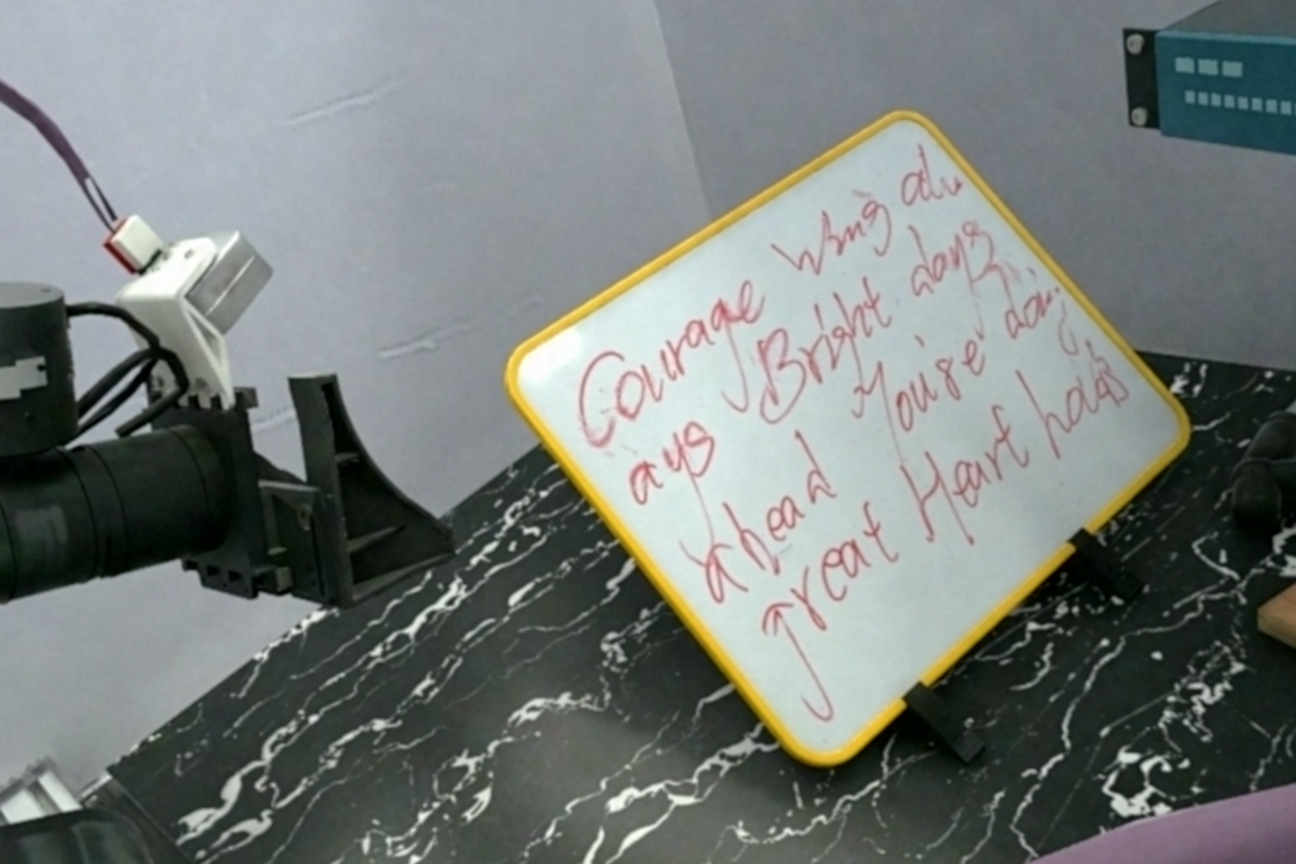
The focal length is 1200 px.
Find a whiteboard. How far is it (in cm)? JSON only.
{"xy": [974, 416], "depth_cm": 69.5}
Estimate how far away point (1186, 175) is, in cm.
78.3
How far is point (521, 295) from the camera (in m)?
1.030
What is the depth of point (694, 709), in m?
0.704
